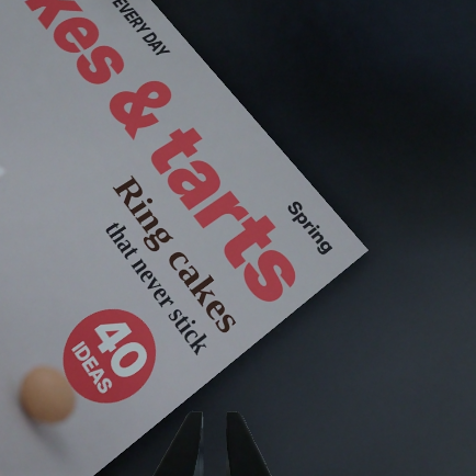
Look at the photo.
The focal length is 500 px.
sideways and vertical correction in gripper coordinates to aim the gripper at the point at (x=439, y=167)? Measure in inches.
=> 3.7 inches right, then 1.2 inches up
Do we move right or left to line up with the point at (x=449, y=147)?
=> right
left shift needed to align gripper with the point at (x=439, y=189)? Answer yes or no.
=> no
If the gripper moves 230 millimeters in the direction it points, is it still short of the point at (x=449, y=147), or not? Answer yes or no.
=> no
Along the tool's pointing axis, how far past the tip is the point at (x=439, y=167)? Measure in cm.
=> 11.4 centimeters
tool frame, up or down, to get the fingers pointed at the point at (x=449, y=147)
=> up
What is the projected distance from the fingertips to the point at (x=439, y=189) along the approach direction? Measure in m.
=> 0.107 meters
